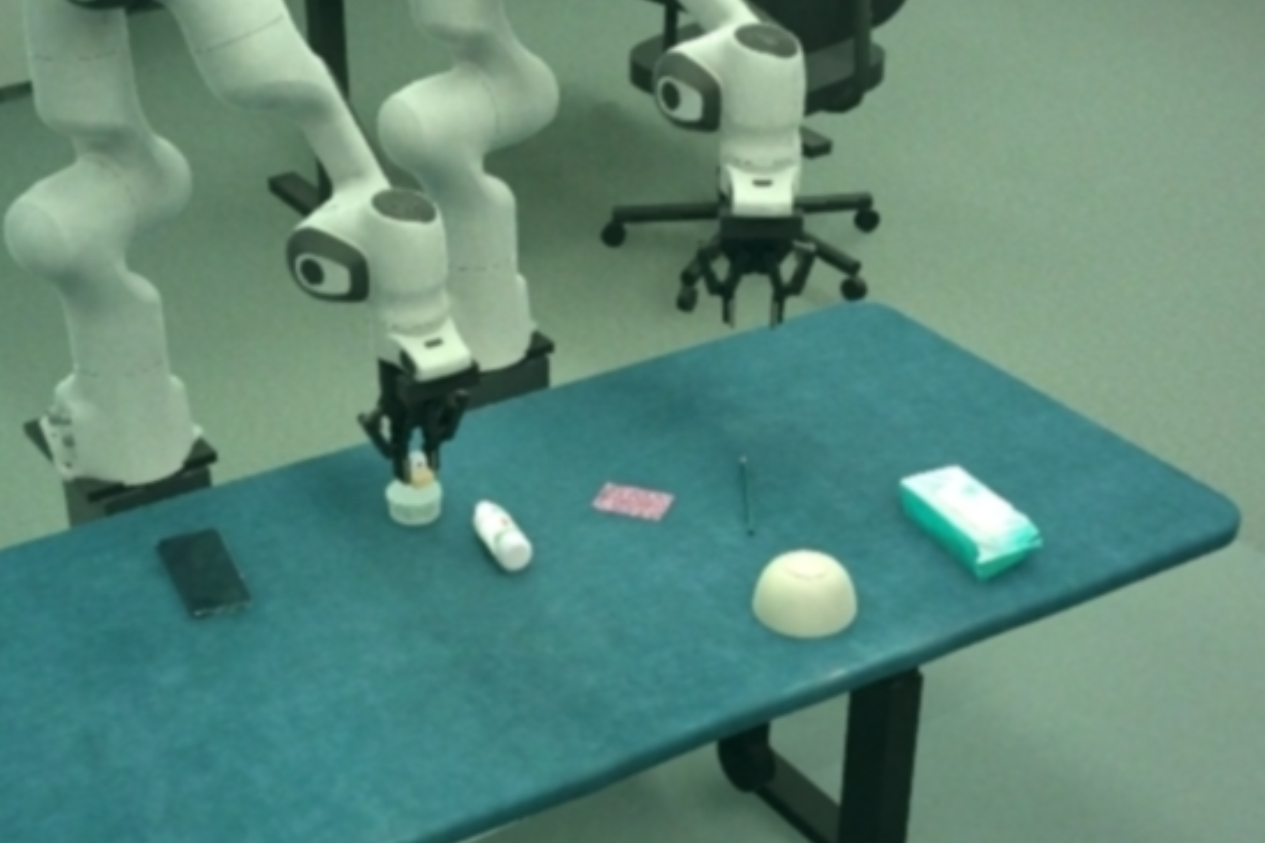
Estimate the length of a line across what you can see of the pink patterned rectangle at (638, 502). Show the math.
Real span ≈ 8.7 cm
Opposite edges: (598, 495), (669, 508)
Span in the image = sqrt((669 - 598)^2 + (508 - 495)^2) = 72 px
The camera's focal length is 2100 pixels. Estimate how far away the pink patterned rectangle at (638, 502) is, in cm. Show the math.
Distance from the camera = focal length * real span / span in the image = 2100 * 8.7 / 72 = 253.8 cm
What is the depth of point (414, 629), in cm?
227.8
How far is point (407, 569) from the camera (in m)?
2.377
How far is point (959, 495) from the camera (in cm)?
240.6
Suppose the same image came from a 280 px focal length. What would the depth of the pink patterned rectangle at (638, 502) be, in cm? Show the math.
Distance from the camera = focal length * real span / span in the image = 280 * 8.7 / 72 = 33.8 cm
